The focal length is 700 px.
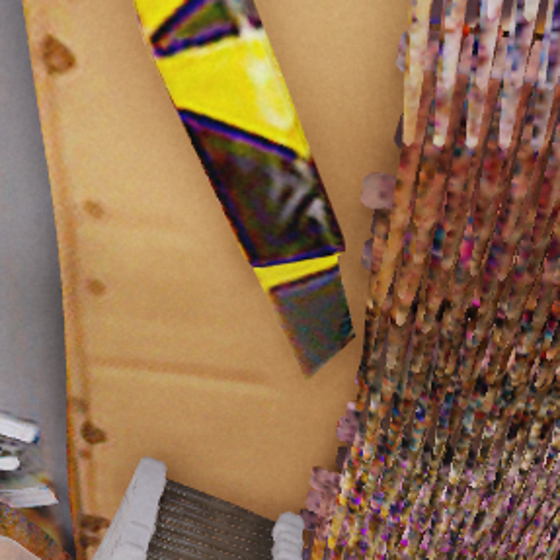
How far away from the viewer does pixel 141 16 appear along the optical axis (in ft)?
0.414

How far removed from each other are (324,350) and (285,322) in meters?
0.012

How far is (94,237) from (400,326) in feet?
0.231

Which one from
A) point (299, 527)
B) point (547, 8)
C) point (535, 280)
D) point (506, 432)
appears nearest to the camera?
point (547, 8)

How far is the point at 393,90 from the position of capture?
0.135 meters

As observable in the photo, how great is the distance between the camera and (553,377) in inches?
6.10

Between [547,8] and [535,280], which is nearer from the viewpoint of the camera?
[547,8]

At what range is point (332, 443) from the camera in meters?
0.187

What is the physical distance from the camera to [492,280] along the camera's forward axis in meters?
0.141

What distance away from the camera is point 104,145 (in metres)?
0.143

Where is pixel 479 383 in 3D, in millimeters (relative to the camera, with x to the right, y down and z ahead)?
(44, 23, 158)

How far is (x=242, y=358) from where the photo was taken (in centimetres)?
17.3

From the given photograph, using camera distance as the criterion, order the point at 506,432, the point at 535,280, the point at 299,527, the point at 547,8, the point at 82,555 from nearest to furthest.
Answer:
the point at 547,8
the point at 535,280
the point at 506,432
the point at 299,527
the point at 82,555

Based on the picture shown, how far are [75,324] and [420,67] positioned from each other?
0.326 feet

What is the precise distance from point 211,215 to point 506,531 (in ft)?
0.366

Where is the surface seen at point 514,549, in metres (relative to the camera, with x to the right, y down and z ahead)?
(0.061, 0.071, 0.183)

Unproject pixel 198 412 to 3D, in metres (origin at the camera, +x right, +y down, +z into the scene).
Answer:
(-0.022, 0.036, 0.184)

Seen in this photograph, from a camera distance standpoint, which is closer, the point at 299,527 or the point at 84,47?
the point at 84,47

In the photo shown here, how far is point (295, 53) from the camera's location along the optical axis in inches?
5.20

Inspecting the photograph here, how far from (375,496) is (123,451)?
71mm

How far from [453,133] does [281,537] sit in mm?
122

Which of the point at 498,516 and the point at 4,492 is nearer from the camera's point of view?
the point at 498,516

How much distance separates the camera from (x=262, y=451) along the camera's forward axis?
0.626ft
